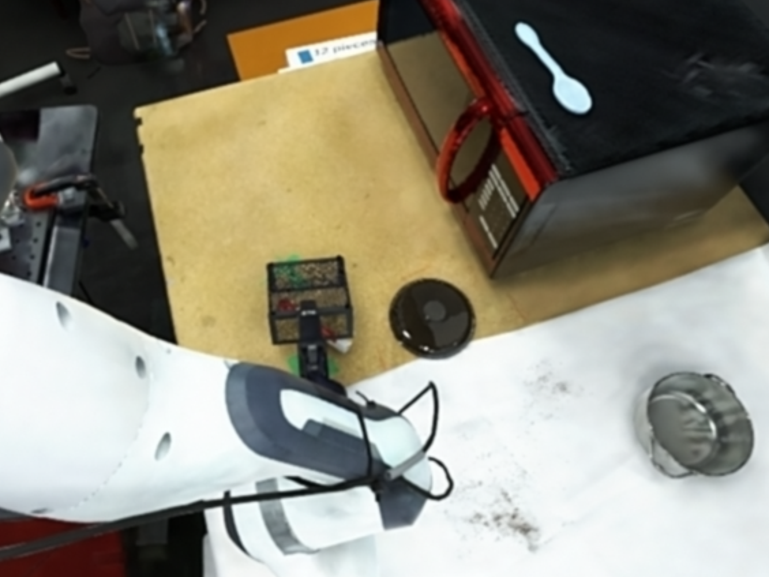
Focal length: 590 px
Edge to edge, how wide is the black pot lid near column 447, row 319 in inches? Return JSON. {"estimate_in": 4.8}
I'm trying to tell which is farther from the camera, the black mesh box or the light blue spoon. Return JSON. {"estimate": "black mesh box"}
What is the depth value of the black pot lid near column 447, row 319 in inches? Return JSON. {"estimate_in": 32.9}
